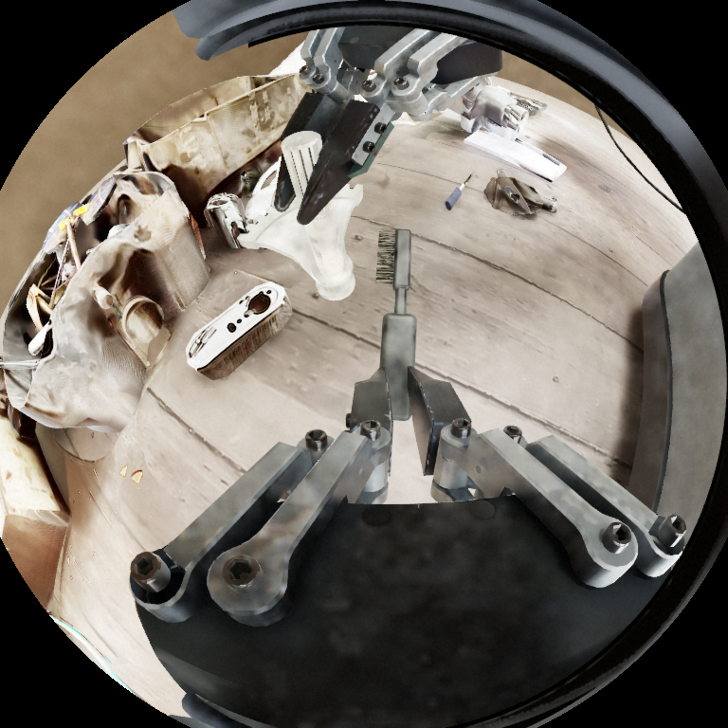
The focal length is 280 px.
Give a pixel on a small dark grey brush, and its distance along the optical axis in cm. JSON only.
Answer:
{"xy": [391, 343], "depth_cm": 12.9}

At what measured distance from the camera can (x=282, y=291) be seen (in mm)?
279

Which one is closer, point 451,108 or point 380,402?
point 380,402

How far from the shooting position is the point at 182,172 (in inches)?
10.79

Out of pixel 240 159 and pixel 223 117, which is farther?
pixel 240 159

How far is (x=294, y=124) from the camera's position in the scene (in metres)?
0.087

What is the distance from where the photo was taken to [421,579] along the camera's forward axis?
0.030 metres

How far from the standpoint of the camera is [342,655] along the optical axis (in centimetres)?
2.0

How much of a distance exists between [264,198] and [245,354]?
21.8 cm

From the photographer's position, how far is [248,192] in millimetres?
406

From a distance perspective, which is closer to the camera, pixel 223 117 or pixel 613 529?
pixel 613 529

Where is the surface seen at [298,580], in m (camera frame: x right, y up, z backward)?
(-0.009, -0.031, -0.030)

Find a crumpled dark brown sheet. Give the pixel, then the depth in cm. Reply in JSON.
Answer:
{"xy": [502, 187], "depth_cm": 36.5}

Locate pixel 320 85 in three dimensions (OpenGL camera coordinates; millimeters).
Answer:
(-18, 119, -75)

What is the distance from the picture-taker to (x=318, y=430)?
0.063 metres

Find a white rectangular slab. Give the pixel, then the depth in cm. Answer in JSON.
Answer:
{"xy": [499, 144], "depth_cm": 45.3}

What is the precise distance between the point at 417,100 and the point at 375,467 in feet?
0.411

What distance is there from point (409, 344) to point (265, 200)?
31.9 centimetres

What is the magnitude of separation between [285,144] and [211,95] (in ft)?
2.246

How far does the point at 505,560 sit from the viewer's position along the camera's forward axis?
0.103 feet
